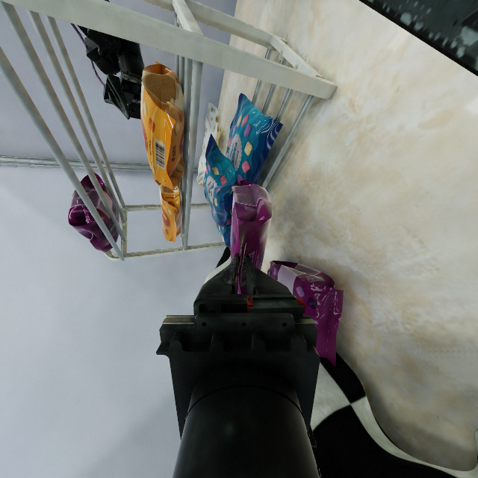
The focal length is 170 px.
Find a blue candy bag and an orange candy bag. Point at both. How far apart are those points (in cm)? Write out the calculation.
Blue candy bag: at (214, 179), depth ≈ 43.5 cm
Orange candy bag: at (157, 130), depth ≈ 23.6 cm
Gap in the image plane ≈ 5.0 cm
Depth gap = 43.5 - 23.6 = 19.9 cm
Straight-line distance = sqrt(gap in the image plane^2 + depth gap^2) = sqrt(5.0^2 + 19.9^2) = 20.5 cm
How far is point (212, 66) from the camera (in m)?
0.617
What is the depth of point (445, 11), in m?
0.145
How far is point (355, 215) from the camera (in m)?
0.233
